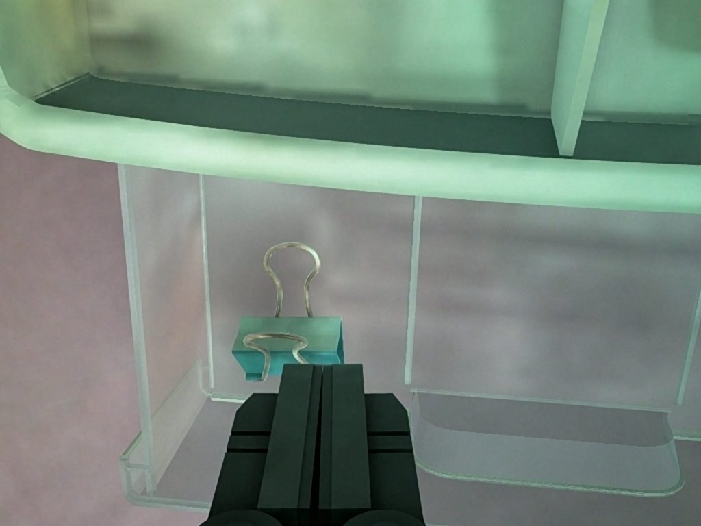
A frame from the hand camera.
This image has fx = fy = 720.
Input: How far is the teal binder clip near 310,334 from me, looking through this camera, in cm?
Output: Estimated at 20.0 cm.
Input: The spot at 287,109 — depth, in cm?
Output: The camera is 11.9 cm from the spot at 287,109.
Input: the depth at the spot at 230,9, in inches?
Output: Somewhere near 4.8 in.
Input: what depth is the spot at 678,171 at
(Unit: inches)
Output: I'd say 4.1 in.
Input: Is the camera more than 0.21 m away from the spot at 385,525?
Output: no
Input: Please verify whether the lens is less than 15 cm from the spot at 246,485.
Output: yes
